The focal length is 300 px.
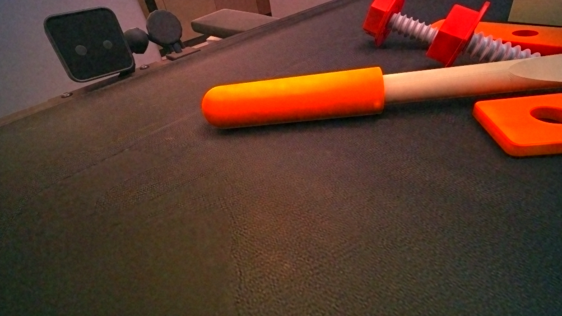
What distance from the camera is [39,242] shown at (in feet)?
0.32

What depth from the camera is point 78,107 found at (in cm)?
19.7

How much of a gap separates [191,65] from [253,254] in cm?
19.2

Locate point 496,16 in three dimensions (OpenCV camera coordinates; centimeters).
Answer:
(15.6, -10.2, 21.3)

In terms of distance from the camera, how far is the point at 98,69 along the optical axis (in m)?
0.21

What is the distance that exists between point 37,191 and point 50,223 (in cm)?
2.8

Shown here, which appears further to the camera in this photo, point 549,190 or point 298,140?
point 298,140

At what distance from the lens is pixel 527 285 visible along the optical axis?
64 millimetres

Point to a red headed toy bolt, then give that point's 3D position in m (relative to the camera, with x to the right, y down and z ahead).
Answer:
(462, 27), at (0.080, -0.057, 0.130)

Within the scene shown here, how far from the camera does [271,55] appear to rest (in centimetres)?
22.3

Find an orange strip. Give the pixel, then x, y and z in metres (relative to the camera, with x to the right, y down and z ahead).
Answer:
[520, 122], at (0.082, -0.012, 0.101)

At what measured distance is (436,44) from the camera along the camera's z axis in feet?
0.45

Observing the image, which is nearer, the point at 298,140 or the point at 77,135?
the point at 298,140

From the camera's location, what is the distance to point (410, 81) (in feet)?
0.39

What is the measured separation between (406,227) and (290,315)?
3.9 centimetres

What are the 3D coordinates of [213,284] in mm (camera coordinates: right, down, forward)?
(-18, 33, 76)

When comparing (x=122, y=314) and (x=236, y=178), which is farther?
(x=236, y=178)

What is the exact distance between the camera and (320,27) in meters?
0.27

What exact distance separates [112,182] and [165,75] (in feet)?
0.41
